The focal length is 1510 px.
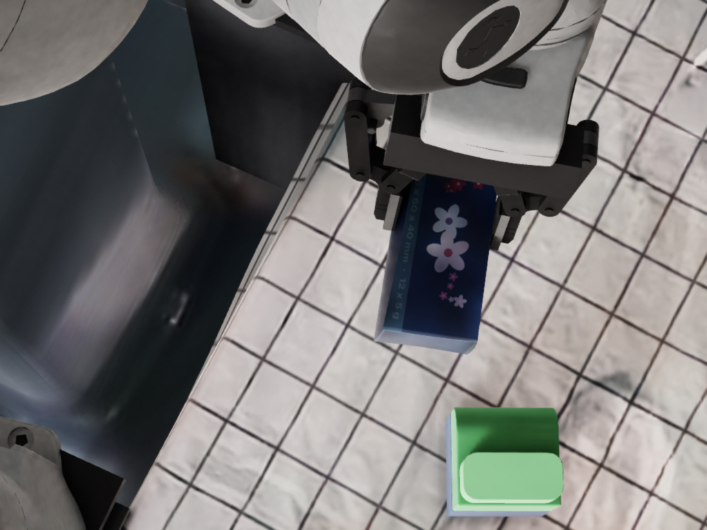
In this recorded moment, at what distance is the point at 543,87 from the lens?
68.1 cm

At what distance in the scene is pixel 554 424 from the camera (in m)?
0.918

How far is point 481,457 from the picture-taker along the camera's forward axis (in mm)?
891

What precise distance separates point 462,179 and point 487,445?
0.822ft

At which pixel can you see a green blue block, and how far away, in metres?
(505, 464), 0.891 metres

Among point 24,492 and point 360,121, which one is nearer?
point 360,121

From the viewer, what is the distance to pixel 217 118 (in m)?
1.374

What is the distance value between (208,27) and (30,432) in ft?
1.193

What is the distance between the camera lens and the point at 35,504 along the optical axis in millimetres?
879

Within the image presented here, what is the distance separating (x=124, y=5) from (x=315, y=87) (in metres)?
0.774

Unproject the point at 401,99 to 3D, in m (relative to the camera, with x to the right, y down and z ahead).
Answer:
(0.022, -0.078, 0.706)

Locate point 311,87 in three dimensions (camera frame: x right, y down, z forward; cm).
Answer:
(-3.3, -14.0, 119.3)

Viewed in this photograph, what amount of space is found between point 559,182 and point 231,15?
1.573ft

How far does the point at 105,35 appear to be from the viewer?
419mm

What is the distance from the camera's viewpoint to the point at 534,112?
26.63 inches

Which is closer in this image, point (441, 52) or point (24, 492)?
point (441, 52)

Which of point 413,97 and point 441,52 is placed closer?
point 441,52

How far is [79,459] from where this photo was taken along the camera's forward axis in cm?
97.1
